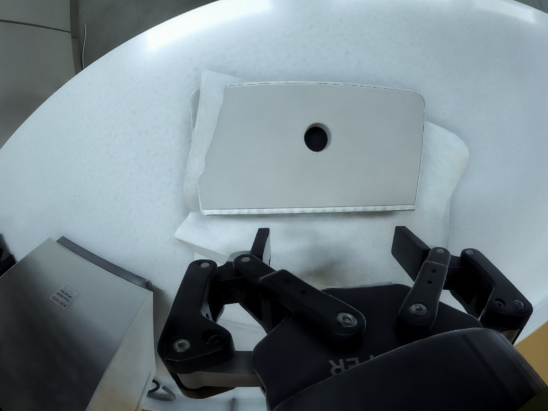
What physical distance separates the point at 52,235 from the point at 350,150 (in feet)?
1.33

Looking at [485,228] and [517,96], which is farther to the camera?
[485,228]

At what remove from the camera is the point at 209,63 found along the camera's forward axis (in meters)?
0.17

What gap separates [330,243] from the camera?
0.22 m

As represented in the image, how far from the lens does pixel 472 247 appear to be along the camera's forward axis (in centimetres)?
23.2

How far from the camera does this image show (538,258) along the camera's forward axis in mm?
241

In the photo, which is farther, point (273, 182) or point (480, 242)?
point (480, 242)

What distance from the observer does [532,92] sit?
0.15 m

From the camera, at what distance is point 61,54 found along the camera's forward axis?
2.307 ft

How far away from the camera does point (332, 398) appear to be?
0.106 ft

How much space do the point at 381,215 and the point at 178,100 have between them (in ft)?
0.69

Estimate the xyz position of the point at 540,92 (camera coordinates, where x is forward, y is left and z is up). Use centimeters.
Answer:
(14.7, -33.8, 14.2)

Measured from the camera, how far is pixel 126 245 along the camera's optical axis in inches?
9.79

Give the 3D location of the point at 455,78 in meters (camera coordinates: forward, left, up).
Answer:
(0.164, -0.171, 0.120)

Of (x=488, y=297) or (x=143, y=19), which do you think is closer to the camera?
(x=488, y=297)

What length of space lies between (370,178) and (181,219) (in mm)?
179

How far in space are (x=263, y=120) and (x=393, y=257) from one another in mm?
172

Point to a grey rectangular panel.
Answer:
[318,146]
